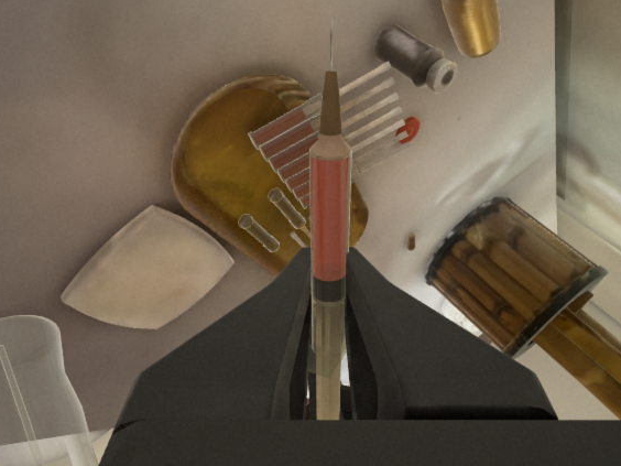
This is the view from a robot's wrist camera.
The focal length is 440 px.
the long golden-brown rod located at (x=617, y=365) depth (from camera)	0.440 metres
point (x=597, y=291) depth (from camera)	1.247 metres
camera distance the brown ribbed holder located at (x=480, y=275) minus the red filled syringe located at (x=334, y=190)	0.394 metres
the dark vial located at (x=414, y=65) depth estimate	0.231 metres
camera range gap point (x=459, y=151) over point (x=133, y=145)	0.200 metres
deeper of point (x=353, y=359) and point (x=460, y=149)	point (x=460, y=149)
camera-to-point (x=477, y=78) distance	0.339 metres
